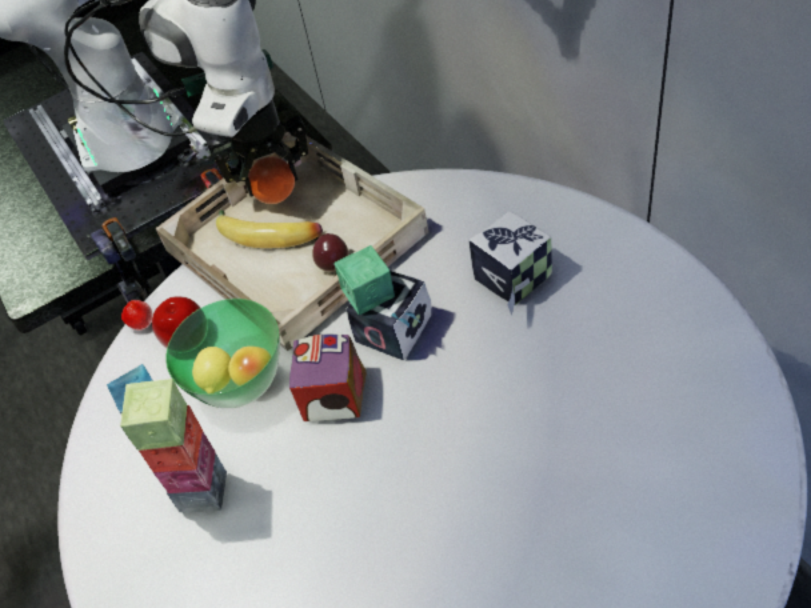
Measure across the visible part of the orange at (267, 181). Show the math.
Real size: about 6.5 cm
Endpoints: (252, 189), (290, 170)
Size in the image = sqrt((290 - 252)^2 + (189 - 170)^2) = 42 px
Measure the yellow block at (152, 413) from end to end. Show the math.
Real size: about 7.4 cm
Endpoints: (149, 381), (157, 447)
Size in the image = sqrt((157 - 149)^2 + (447 - 381)^2) = 66 px
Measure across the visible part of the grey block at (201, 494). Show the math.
Real size: about 7.2 cm
Endpoints: (180, 512), (226, 475)
Size in the image = sqrt((226 - 180)^2 + (512 - 475)^2) = 59 px
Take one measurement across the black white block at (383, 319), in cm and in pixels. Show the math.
Real size: about 11.0 cm
Endpoints: (369, 346), (408, 276)
Size in the image = sqrt((408 - 369)^2 + (346 - 276)^2) = 80 px
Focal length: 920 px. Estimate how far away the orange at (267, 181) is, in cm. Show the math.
Distance from the camera = focal length * real size / size in the image = 920 * 6.5 / 42 = 142.4 cm
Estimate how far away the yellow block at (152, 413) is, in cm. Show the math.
Distance from the camera = focal length * real size / size in the image = 920 * 7.4 / 66 = 103.2 cm
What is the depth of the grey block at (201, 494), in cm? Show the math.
Distance from the camera = focal length * real size / size in the image = 920 * 7.2 / 59 = 112.3 cm
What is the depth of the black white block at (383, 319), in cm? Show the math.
Distance from the camera = focal length * real size / size in the image = 920 * 11.0 / 80 = 126.5 cm
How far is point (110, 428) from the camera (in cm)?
123.8
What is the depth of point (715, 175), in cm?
157.7
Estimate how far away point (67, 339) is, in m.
2.806
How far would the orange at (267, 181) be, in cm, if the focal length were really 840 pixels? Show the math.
Distance from the camera = focal length * real size / size in the image = 840 * 6.5 / 42 = 130.0 cm
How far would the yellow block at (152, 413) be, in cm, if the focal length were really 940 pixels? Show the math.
Distance from the camera = focal length * real size / size in the image = 940 * 7.4 / 66 = 105.4 cm
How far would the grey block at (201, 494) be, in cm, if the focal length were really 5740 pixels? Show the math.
Distance from the camera = focal length * real size / size in the image = 5740 * 7.2 / 59 = 700.5 cm
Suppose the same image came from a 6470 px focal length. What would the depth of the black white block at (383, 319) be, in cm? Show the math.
Distance from the camera = focal length * real size / size in the image = 6470 * 11.0 / 80 = 889.6 cm
